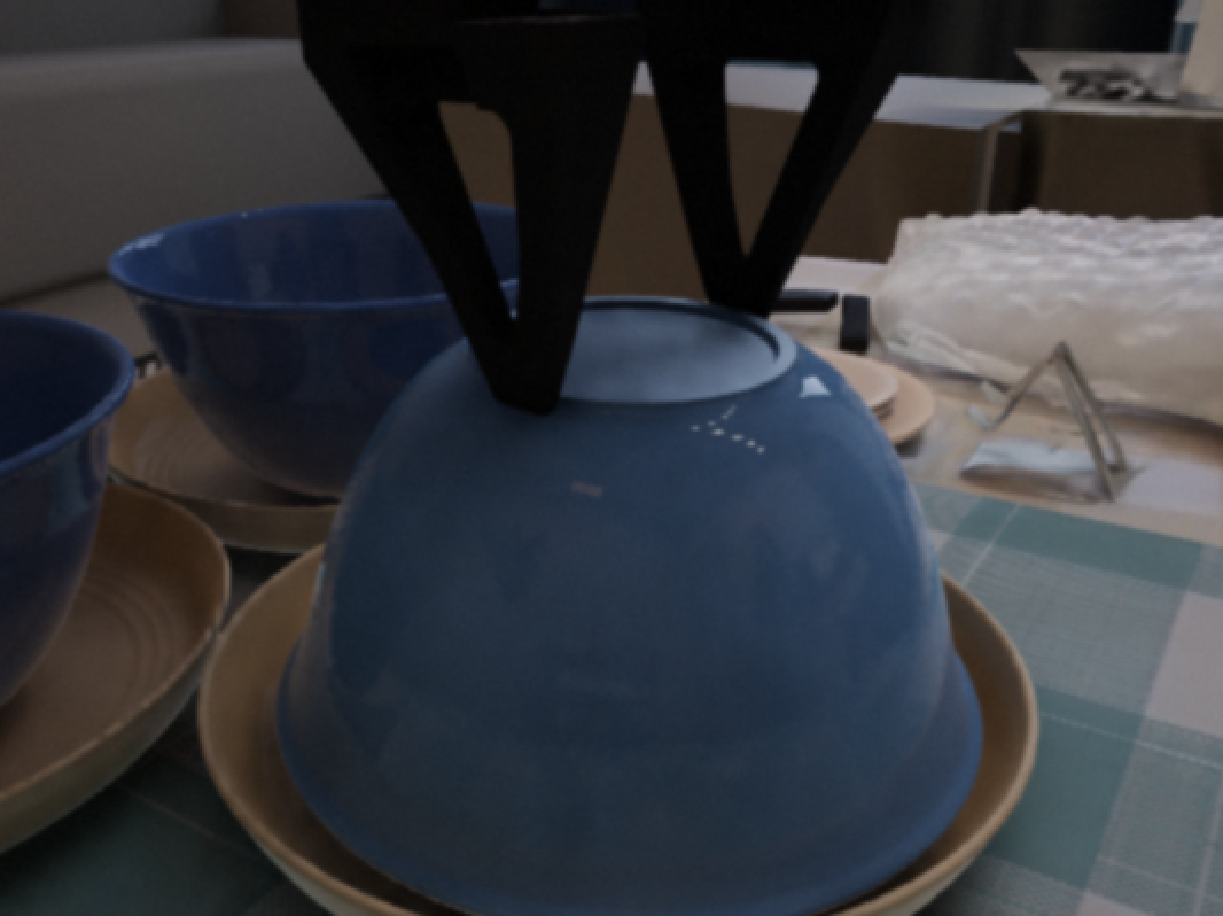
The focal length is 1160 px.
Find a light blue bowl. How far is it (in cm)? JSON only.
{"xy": [687, 655], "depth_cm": 21.0}
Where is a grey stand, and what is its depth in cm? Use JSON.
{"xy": [1075, 462], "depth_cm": 66.7}
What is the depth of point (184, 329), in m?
0.366
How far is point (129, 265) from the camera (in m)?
0.413
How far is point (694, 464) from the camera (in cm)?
21.6
